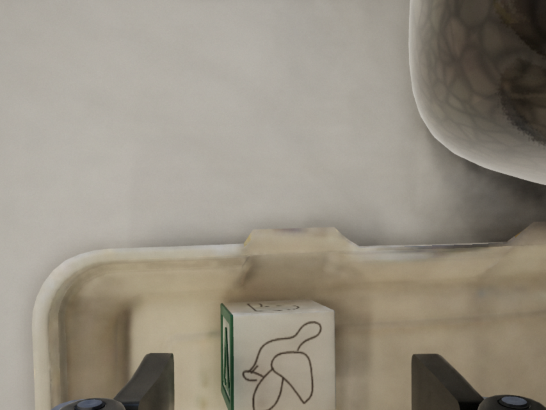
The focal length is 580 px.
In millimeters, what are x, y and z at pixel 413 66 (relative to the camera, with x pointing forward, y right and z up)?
(174, 42, 41)

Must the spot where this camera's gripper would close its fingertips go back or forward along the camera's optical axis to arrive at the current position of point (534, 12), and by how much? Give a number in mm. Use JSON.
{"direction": "back", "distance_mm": 35}

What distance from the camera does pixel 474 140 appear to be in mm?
164

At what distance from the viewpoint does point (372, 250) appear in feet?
0.578

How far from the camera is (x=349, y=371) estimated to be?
204 millimetres

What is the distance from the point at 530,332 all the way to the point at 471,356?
0.025 meters

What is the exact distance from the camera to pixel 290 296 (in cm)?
20.2

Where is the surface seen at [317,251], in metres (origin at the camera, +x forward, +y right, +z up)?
(0.173, 0.013, -0.014)

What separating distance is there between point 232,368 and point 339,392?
5.3cm

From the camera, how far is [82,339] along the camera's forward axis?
17.4cm

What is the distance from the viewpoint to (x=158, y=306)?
0.638ft

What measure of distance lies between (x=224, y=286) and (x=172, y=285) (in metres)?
0.017

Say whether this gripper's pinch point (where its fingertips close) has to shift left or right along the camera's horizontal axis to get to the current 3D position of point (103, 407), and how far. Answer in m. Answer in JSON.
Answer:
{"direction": "left", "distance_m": 0.034}

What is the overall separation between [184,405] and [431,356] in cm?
9.1

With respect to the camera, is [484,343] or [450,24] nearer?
[450,24]

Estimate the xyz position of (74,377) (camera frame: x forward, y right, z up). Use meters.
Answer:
(0.171, -0.058, -0.050)

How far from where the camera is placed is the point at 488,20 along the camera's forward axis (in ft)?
0.411

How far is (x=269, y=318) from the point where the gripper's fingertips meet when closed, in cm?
2.4

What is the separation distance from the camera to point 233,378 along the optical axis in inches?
6.60

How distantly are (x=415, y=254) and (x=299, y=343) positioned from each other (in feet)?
0.153

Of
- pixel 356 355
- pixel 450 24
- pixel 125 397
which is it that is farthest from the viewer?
pixel 356 355

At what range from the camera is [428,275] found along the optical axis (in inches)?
7.97

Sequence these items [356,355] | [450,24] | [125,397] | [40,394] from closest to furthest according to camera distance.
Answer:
[125,397]
[450,24]
[40,394]
[356,355]

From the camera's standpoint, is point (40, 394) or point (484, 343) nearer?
point (40, 394)

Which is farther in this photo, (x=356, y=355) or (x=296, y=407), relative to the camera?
(x=356, y=355)

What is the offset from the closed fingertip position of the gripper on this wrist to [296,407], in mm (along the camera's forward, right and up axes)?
(20, 2, -13)

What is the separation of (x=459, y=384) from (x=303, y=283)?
0.283 feet
